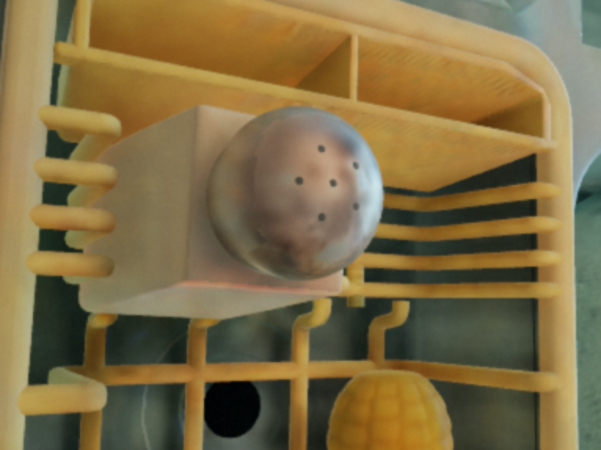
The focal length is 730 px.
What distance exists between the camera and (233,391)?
22.4cm

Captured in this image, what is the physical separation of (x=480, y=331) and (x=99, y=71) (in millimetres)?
122

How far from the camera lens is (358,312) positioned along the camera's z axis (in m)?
0.216

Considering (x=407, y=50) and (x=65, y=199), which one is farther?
(x=65, y=199)

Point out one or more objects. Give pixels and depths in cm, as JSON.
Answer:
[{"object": "yellow dish rack", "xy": [378, 69], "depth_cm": 16.7}]

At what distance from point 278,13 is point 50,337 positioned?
0.305ft

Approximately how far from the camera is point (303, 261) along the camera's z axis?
0.334ft

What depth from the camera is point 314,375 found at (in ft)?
0.648

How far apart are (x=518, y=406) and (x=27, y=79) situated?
0.138 metres

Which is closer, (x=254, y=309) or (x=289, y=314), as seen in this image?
(x=254, y=309)

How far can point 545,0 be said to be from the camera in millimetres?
189

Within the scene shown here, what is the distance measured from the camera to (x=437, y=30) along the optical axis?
16.2 cm

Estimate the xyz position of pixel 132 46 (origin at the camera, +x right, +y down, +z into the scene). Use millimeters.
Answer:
(-34, -36, 151)

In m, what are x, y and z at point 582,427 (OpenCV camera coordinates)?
(0.097, 0.070, 0.248)

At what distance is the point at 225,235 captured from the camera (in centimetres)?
10.8

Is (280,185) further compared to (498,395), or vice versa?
(498,395)

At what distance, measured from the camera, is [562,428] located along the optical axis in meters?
0.170

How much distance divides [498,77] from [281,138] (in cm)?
9.2
